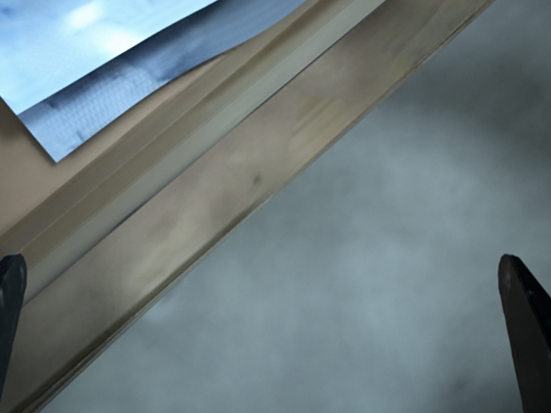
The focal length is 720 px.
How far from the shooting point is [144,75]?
0.17 m

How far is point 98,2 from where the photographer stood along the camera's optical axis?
13.8cm

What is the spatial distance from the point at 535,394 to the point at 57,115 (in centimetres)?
11.8

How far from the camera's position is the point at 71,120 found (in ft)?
0.55

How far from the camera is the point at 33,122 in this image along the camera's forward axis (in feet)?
0.54

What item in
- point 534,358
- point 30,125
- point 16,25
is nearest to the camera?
point 534,358

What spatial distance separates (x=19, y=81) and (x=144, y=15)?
0.03 m

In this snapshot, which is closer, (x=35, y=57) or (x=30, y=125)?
(x=35, y=57)

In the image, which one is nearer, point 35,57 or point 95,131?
point 35,57

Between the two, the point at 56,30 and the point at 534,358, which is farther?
the point at 56,30

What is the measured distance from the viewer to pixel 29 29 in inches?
5.29

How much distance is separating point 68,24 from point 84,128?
36mm

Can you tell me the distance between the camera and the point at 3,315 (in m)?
0.12

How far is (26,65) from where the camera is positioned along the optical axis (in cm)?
13.5

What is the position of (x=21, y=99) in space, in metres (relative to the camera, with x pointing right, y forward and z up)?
(-0.048, 0.136, 0.020)

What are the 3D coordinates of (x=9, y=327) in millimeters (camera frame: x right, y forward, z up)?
(-45, 123, -21)

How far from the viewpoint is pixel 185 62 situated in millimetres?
174

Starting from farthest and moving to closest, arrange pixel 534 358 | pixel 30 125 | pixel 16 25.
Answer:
pixel 30 125
pixel 16 25
pixel 534 358

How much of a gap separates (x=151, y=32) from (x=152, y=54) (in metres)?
0.03

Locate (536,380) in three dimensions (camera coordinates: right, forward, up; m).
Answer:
(0.041, 0.112, -0.027)

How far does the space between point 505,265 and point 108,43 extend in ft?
0.28

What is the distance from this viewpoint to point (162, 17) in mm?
141
